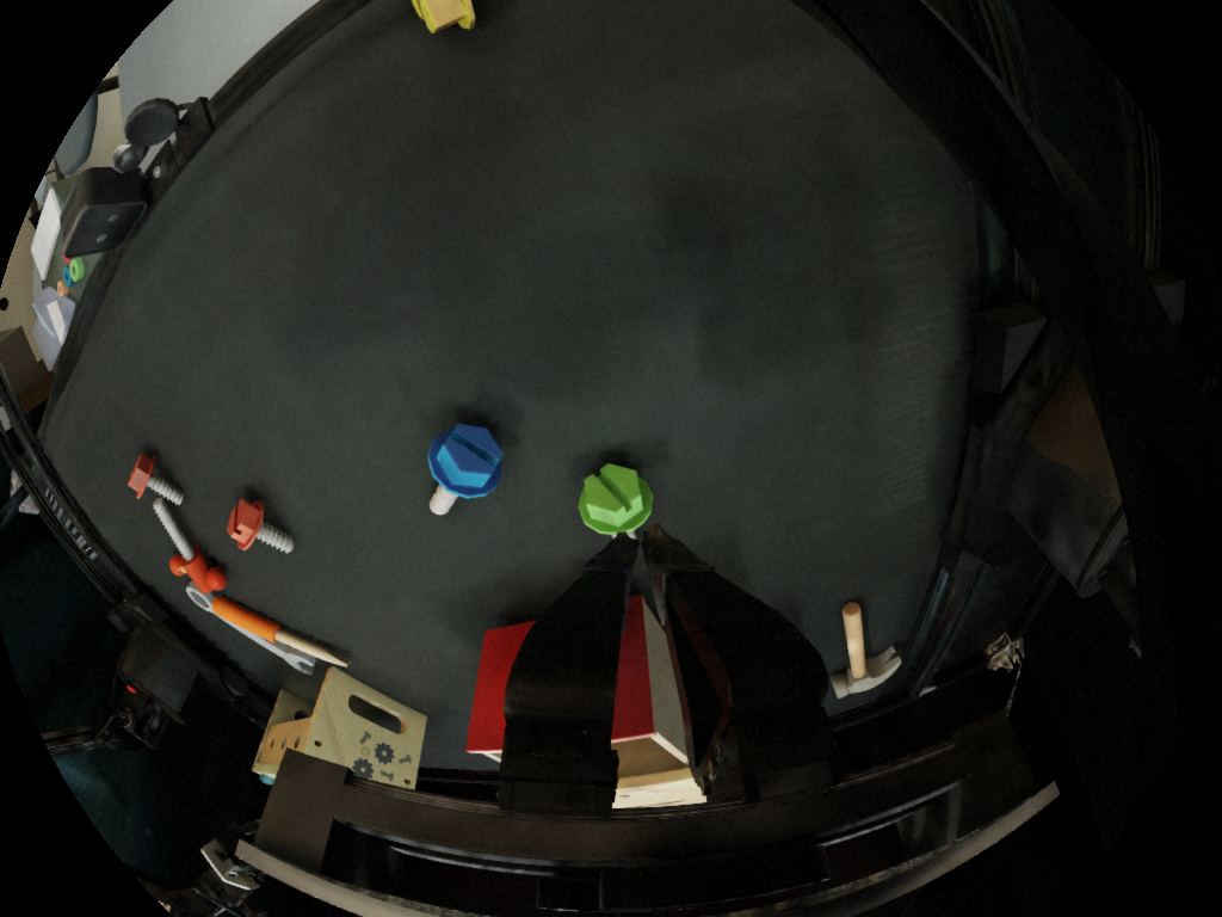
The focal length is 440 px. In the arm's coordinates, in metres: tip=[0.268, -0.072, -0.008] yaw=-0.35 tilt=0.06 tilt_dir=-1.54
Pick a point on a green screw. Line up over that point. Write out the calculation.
Green screw: pixel (599, 508)
Going straight down, the gripper lands at: (628, 436)
Offset right in the image ~ -0.014 m
Offset up in the image ~ -0.017 m
Image right, in the arm's axes = (cos(yaw), sin(yaw)) = (cos(-0.35), sin(-0.35)) = (0.939, -0.343)
Image up, in the arm's axes = (-sin(yaw), cos(yaw)) = (0.343, 0.939)
Move = offset right * image right + offset up * image up = -0.014 * (0.939, -0.343) + (-0.017) * (0.343, 0.939) = (-0.019, -0.011) m
New position = tip + move = (0.268, -0.072) + (-0.019, -0.011) = (0.249, -0.083) m
Distance to move = sqrt((-0.019)**2 + (-0.011)**2) = 0.022 m
Already lined up (within 0.02 m)? 0.022 >= 0.02, so no
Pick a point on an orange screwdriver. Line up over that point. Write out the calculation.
Orange screwdriver: pixel (250, 622)
Going straight down, the gripper lands at: (628, 436)
Offset right in the image ~ -0.341 m
Offset up in the image ~ -0.181 m
Image right, in the arm's axes = (cos(yaw), sin(yaw)) = (cos(-0.35), sin(-0.35)) = (0.939, -0.343)
Image up, in the arm's axes = (-sin(yaw), cos(yaw)) = (0.343, 0.939)
Move = offset right * image right + offset up * image up = -0.341 * (0.939, -0.343) + (-0.181) * (0.343, 0.939) = (-0.382, -0.053) m
New position = tip + move = (0.268, -0.072) + (-0.382, -0.053) = (-0.114, -0.125) m
Distance to move = sqrt((-0.382)**2 + (-0.053)**2) = 0.386 m
Already lined up (within 0.02 m)? 0.386 >= 0.02, so no
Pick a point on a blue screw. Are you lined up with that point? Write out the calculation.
Blue screw: pixel (469, 459)
Going straight down, the gripper lands at: (628, 436)
Offset right in the image ~ -0.067 m
Offset up in the image ~ 0.006 m (as if seen from straight overhead; perspective puts the point's pixel below the landing spot)
Image right, in the arm's axes = (cos(yaw), sin(yaw)) = (cos(-0.35), sin(-0.35)) = (0.939, -0.343)
Image up, in the arm's axes = (-sin(yaw), cos(yaw)) = (0.343, 0.939)
Move = offset right * image right + offset up * image up = -0.067 * (0.939, -0.343) + 0.006 * (0.343, 0.939) = (-0.061, 0.029) m
New position = tip + move = (0.268, -0.072) + (-0.061, 0.029) = (0.207, -0.043) m
Distance to move = sqrt((-0.061)**2 + 0.029**2) = 0.068 m
Lined up (within 0.02 m)? 0.068 >= 0.02, so no
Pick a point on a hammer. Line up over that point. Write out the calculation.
Hammer: pixel (843, 683)
Going straight down, the gripper lands at: (628, 436)
Offset right in the image ~ 0.219 m
Offset up in the image ~ -0.273 m
Image right, in the arm's axes = (cos(yaw), sin(yaw)) = (cos(-0.35), sin(-0.35)) = (0.939, -0.343)
Image up, in the arm's axes = (-sin(yaw), cos(yaw)) = (0.343, 0.939)
Move = offset right * image right + offset up * image up = 0.219 * (0.939, -0.343) + (-0.273) * (0.343, 0.939) = (0.112, -0.331) m
New position = tip + move = (0.268, -0.072) + (0.112, -0.331) = (0.380, -0.403) m
Distance to move = sqrt(0.112**2 + (-0.331)**2) = 0.349 m
Already lined up (within 0.02 m)? 0.349 >= 0.02, so no
